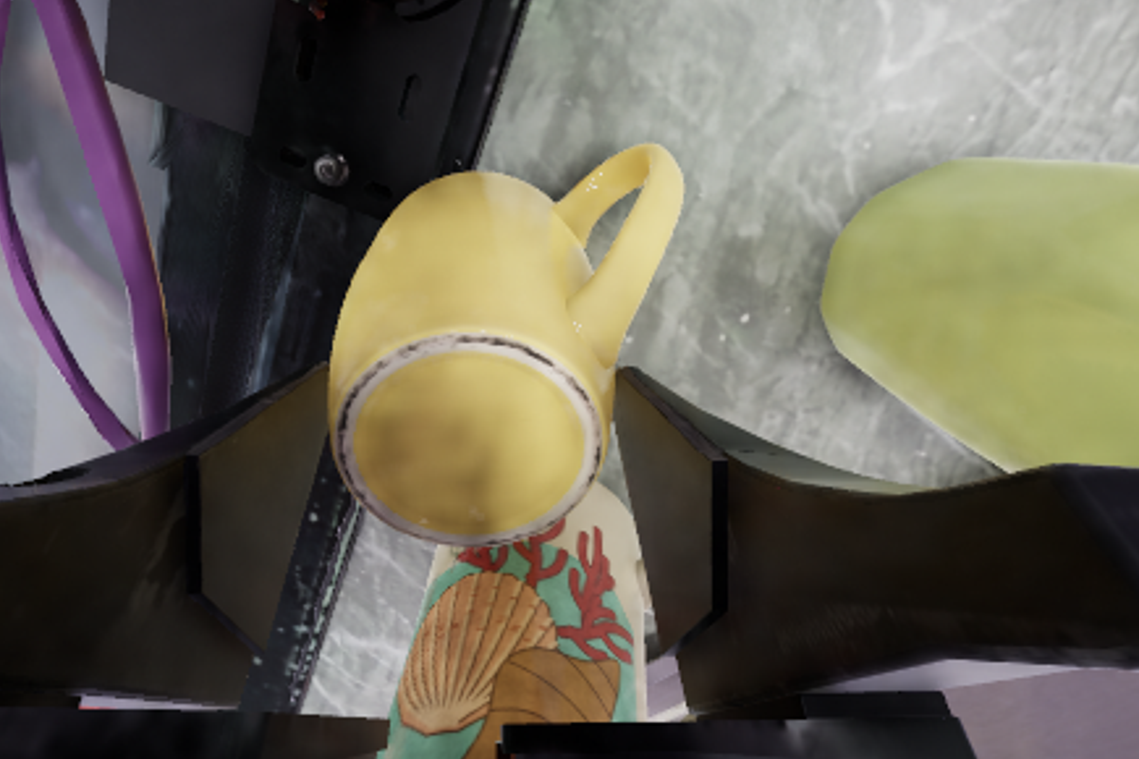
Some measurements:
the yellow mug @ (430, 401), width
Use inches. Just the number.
2.6
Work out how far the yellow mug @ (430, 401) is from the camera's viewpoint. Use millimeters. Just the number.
102
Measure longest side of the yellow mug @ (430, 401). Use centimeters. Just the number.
10.6
